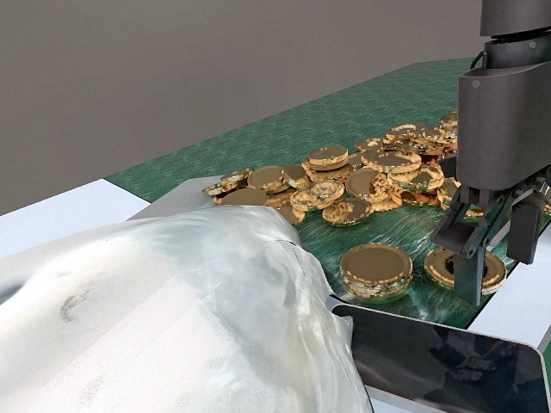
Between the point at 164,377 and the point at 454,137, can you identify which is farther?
the point at 454,137

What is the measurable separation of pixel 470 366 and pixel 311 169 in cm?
42.9

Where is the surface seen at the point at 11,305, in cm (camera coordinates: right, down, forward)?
(-24.0, 9.0, 29.7)

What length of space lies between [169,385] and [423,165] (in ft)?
1.433

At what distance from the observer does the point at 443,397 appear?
224 mm

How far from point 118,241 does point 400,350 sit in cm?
31.1

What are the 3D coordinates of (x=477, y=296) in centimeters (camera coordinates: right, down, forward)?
(17.4, 7.7, 28.1)

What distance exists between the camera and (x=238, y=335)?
0.787ft

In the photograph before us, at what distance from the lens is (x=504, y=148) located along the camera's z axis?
220 millimetres

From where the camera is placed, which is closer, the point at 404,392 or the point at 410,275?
the point at 404,392

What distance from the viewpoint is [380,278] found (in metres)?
0.326

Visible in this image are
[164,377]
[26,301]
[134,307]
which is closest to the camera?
[164,377]

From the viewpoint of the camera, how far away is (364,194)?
50.7 centimetres

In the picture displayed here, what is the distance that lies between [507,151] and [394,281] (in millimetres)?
151

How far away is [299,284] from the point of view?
298 mm

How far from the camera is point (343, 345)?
0.263m

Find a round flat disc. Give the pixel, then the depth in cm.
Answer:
[331, 186], 51.9 cm

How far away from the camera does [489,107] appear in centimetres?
21.2
